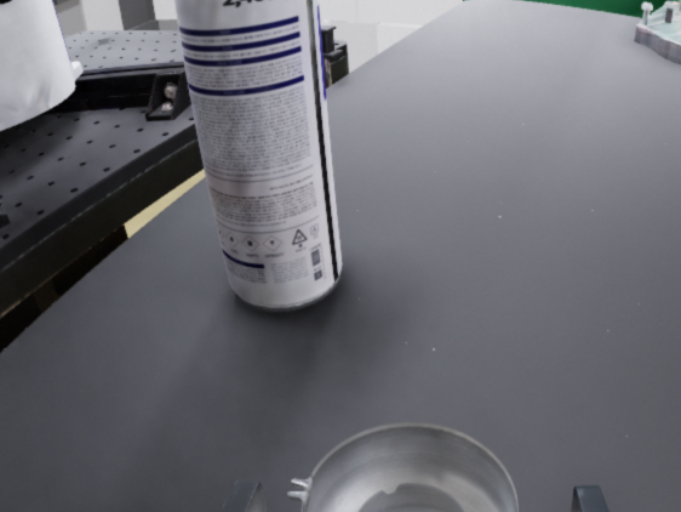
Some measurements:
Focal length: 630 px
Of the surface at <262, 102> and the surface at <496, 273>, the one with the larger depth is the surface at <496, 273>.
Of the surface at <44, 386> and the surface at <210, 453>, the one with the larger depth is the surface at <44, 386>.
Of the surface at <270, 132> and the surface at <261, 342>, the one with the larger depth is the surface at <261, 342>.
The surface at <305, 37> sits 247 millimetres from the camera.
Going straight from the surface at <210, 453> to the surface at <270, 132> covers 132 millimetres.
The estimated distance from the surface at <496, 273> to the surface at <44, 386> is 237 millimetres.
